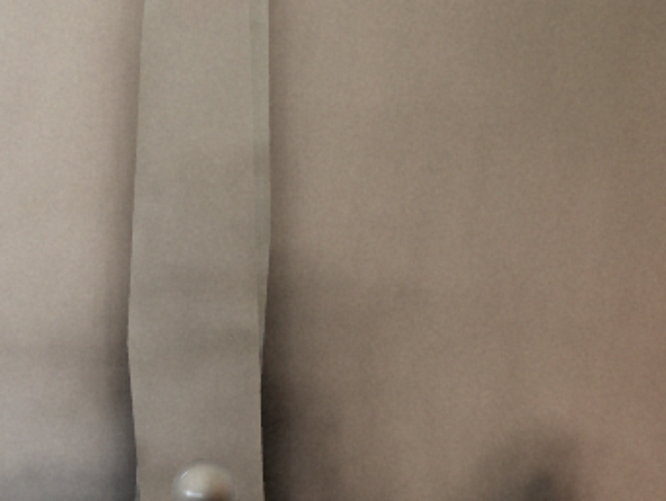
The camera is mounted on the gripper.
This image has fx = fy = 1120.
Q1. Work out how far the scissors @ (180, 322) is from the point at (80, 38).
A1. roughly 3.7 centimetres

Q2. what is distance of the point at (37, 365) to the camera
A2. roughly 12.7 centimetres

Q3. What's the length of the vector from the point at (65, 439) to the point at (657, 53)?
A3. roughly 8.4 centimetres

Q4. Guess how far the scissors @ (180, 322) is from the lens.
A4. roughly 12.5 centimetres

